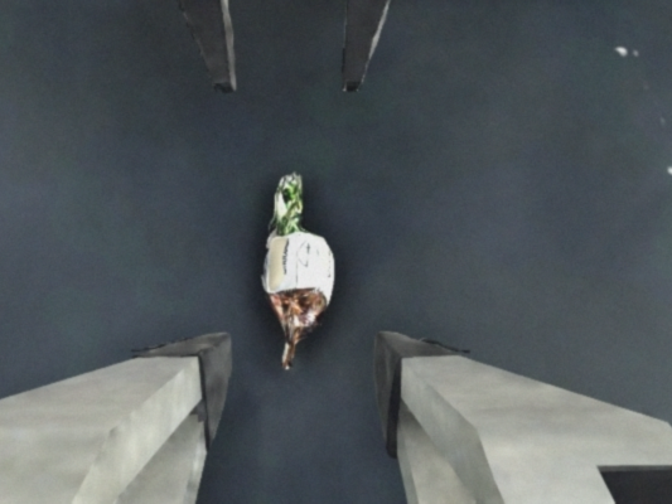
Report the depth value at the candy at pixel column 308, row 291.
202 mm
Which sits in front relative to the camera, the point at column 359, row 319 or the point at column 517, row 500?
the point at column 517, row 500
Need the farther of the point at column 595, row 344 and the point at column 28, row 421 from the camera.
the point at column 595, row 344
the point at column 614, row 266 or the point at column 457, row 76 nearer to camera
the point at column 614, row 266
Where along the depth axis is the point at column 82, row 140, counting from the camera?
248 mm
